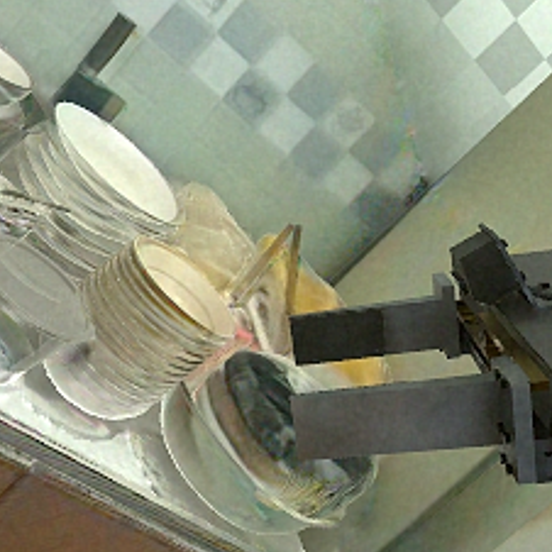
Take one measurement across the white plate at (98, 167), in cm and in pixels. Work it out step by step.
True size ≈ 23.9 cm
Edges: (55, 107), (174, 226)
Size in the image = √((174 − 55)² + (226 − 107)²) = 168 px
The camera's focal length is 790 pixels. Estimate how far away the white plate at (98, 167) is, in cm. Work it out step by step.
Depth = focal length × true size / size in the image = 790 × 23.9 / 168 = 112.4 cm
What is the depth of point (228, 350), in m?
1.104
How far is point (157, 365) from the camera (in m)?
0.927
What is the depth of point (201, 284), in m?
1.063
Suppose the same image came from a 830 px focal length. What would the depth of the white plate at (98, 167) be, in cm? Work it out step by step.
Depth = focal length × true size / size in the image = 830 × 23.9 / 168 = 118.1 cm
